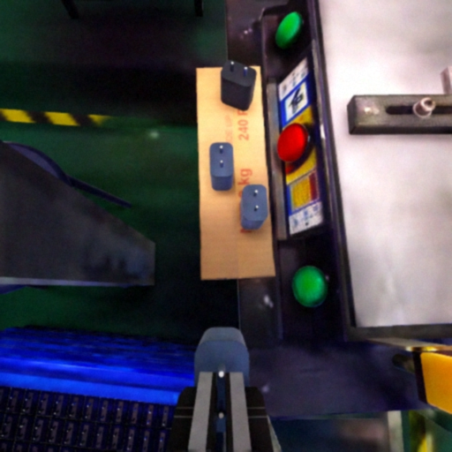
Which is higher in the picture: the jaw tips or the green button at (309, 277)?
In the picture, the green button at (309, 277) appears higher than the jaw tips.
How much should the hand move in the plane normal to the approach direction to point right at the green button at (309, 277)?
To center the green button at (309, 277) on the tool axis, the gripper moves 8.1 centimeters right and 1.3 centimeters down.
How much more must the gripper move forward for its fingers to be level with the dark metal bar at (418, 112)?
Still 17.6 centimeters.
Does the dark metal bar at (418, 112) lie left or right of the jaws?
Right, I think.
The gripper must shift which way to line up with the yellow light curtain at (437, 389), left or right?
The answer is right.
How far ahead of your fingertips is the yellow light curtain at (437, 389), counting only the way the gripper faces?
Roughly 6.0 centimeters ahead of the tips.
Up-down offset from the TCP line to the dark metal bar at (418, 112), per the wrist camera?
You need 13.5 centimeters up.
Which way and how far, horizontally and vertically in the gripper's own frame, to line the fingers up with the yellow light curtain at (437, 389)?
It's 12.7 centimeters right and 4.0 centimeters down in the gripper's frame.
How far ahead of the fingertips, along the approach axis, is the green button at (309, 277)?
17.9 centimeters from the fingertips.
